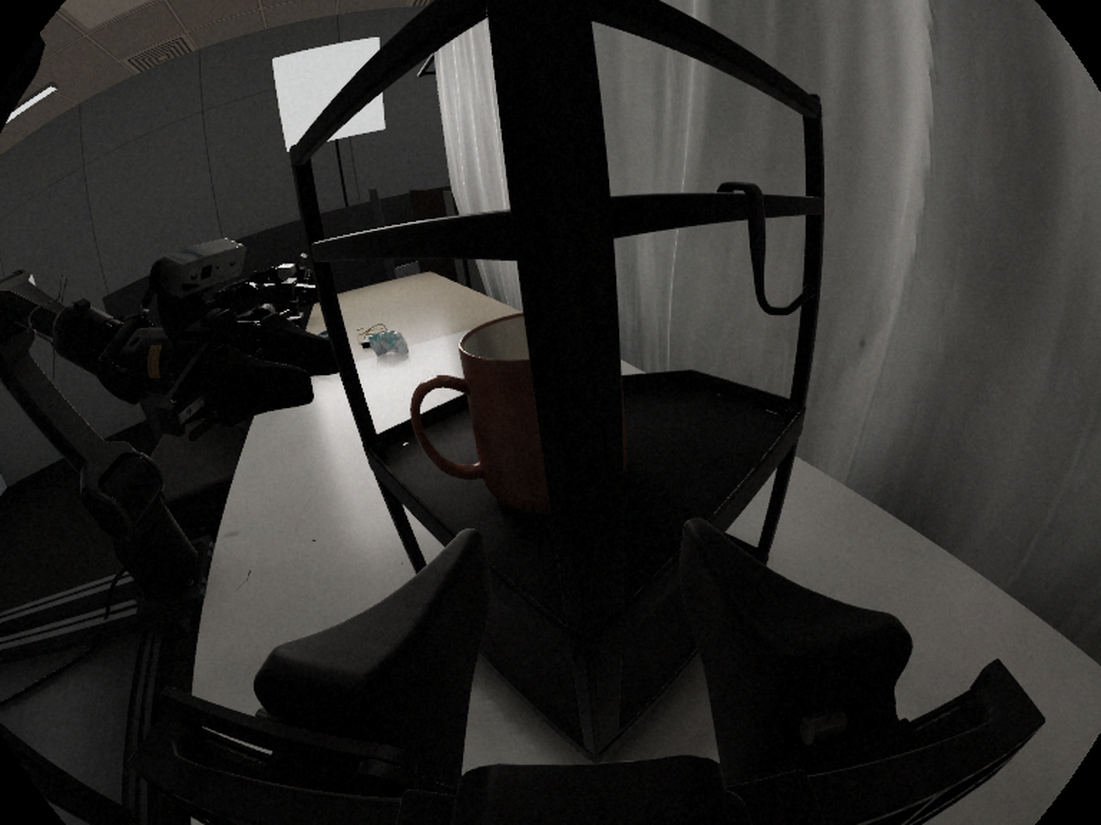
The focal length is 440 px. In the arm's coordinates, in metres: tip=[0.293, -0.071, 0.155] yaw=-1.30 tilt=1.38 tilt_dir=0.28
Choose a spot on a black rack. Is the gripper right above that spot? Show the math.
Black rack: pixel (556, 576)
Where the gripper would land: (600, 768)
Error right in the picture ≈ -0.015 m
Error up in the picture ≈ 0.048 m
Picture right, in the arm's axes = (cos(yaw), sin(yaw)) = (cos(-1.30), sin(-1.30)) = (0.267, -0.964)
Picture up, in the arm's axes = (-sin(yaw), cos(yaw)) = (0.964, 0.267)
Move = error right × picture right + error up × picture up = -0.015 × (0.267, -0.964) + 0.048 × (0.964, 0.267) = (0.042, 0.027) m
Target = tip + move = (0.293, -0.071) + (0.042, 0.027) = (0.335, -0.044) m
Length of the move = √(0.042² + 0.027²) = 0.050 m
Lined up (within 0.02 m)? 0.050 ≥ 0.02, so no
